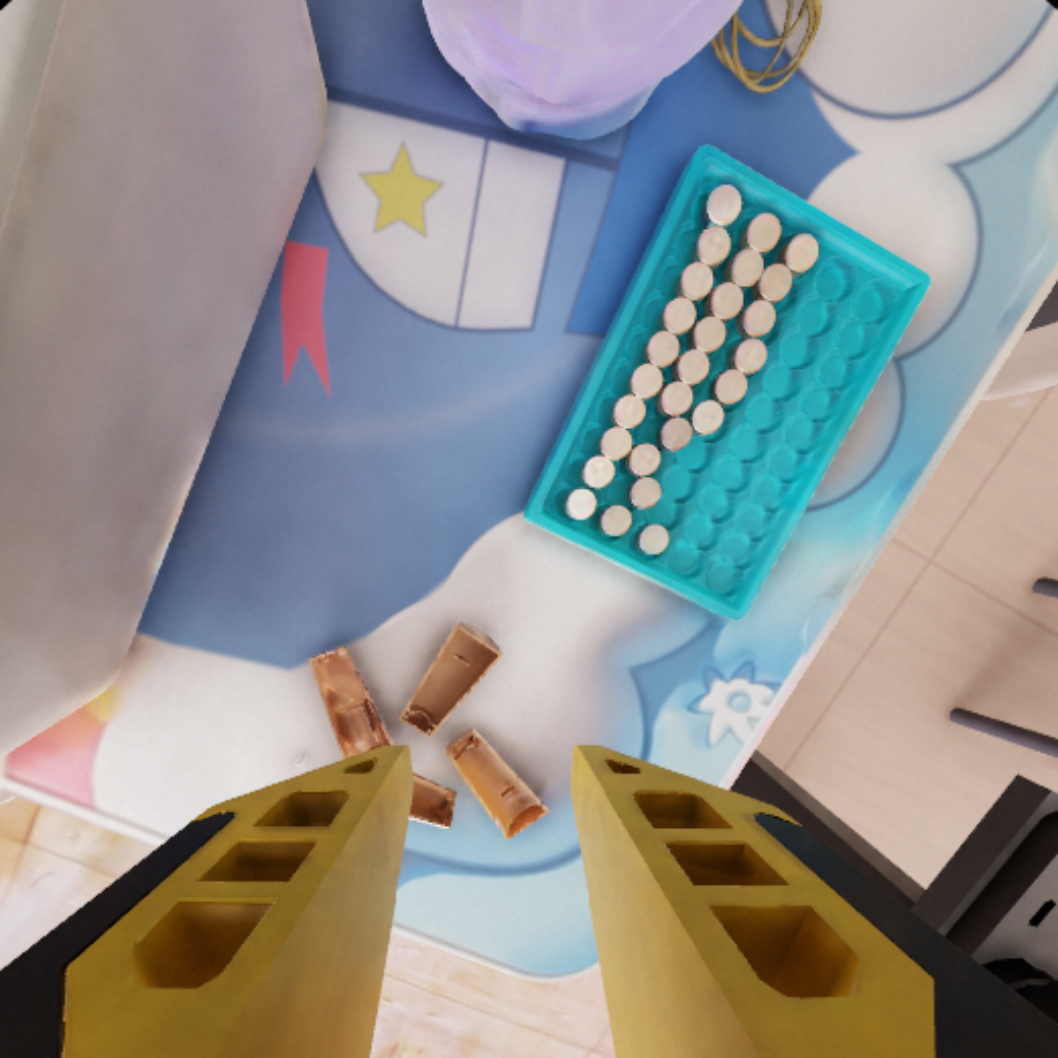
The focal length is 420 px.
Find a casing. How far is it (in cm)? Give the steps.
Location: (468, 652)
Endpoints: (407, 724), (485, 633)
Apparent size = sqrt((485 - 407)**2 + (724 - 633)**2) = 120 px
Physical size ~ 5.0 cm
Distance from the camera = focal length * physical size / apparent size = 420 * 5.0 / 120 = 17.5 cm
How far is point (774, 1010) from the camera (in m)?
0.035
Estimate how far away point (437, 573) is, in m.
0.169
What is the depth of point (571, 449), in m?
0.154
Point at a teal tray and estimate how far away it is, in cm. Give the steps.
Location: (862, 305)
Endpoints: (609, 327), (836, 453)
Apparent size = sqrt((836 - 609)**2 + (453 - 327)**2) = 260 px
Physical size ~ 9.5 cm
Distance from the camera = focal length * physical size / apparent size = 420 * 9.5 / 260 = 15.3 cm
